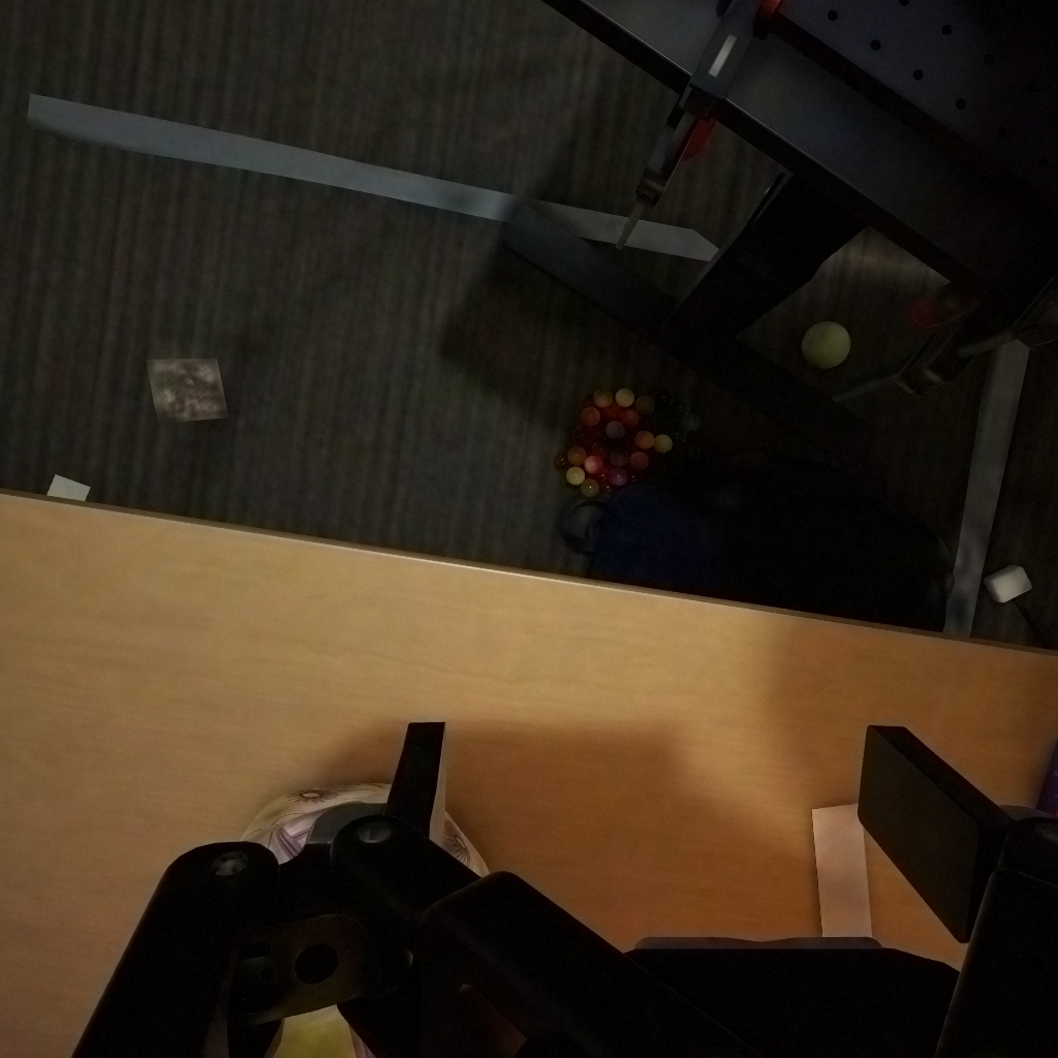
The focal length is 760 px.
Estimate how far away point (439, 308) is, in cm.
113.3
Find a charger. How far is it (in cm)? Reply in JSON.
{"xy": [999, 585], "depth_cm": 115.1}
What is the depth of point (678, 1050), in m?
0.068
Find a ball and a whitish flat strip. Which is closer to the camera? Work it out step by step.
Ball: at (830, 351), depth ≈ 109.1 cm
Whitish flat strip: at (850, 872), depth ≈ 42.1 cm
Comparison: 42.1 < 109.1
Closer to the camera: whitish flat strip
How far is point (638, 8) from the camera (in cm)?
38.3
